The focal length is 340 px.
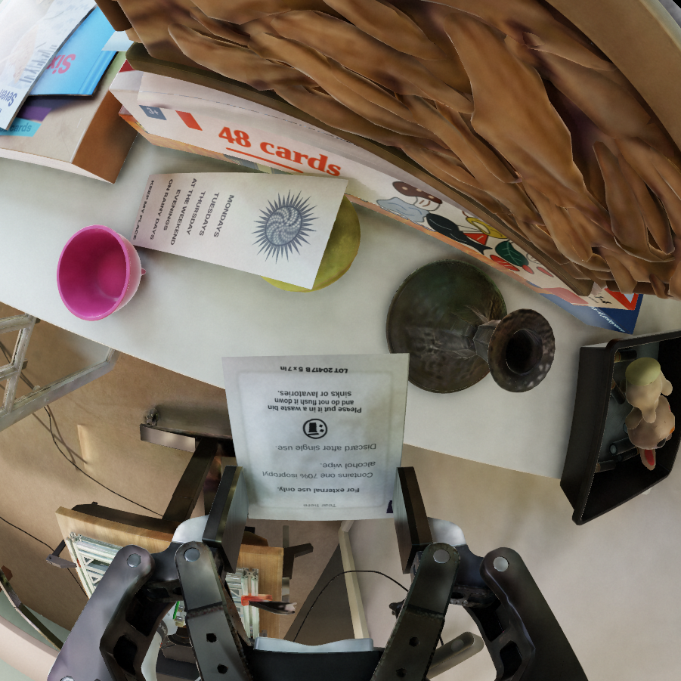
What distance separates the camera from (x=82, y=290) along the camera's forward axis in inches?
7.31

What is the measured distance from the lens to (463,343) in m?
0.193

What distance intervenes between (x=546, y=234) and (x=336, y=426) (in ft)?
0.310

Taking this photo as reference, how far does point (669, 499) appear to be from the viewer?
0.271m

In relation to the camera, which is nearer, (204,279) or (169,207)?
(169,207)

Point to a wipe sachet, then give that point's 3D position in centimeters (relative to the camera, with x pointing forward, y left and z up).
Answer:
[338, 435], at (11.9, 0.1, -3.4)

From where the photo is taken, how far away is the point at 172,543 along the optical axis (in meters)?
0.089

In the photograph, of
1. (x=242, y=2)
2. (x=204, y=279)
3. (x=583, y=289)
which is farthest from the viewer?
(x=204, y=279)

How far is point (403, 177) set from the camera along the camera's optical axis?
0.363 ft

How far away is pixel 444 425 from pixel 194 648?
0.738 ft

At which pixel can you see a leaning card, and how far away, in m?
(255, 217), 0.154 m

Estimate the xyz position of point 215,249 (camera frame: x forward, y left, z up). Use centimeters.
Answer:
(16.4, 6.4, 4.8)

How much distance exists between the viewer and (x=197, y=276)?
209 mm

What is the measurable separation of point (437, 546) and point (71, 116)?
27.7cm

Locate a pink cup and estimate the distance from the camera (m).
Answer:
(110,268), 0.196 m

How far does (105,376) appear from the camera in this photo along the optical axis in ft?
4.015

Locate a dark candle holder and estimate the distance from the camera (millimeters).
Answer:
(460, 343), 196 millimeters

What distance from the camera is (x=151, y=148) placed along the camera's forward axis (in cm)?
18.9

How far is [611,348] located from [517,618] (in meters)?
0.215

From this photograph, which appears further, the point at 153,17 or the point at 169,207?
the point at 169,207

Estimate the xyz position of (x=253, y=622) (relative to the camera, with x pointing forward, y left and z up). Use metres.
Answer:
(0.634, 0.215, -0.708)
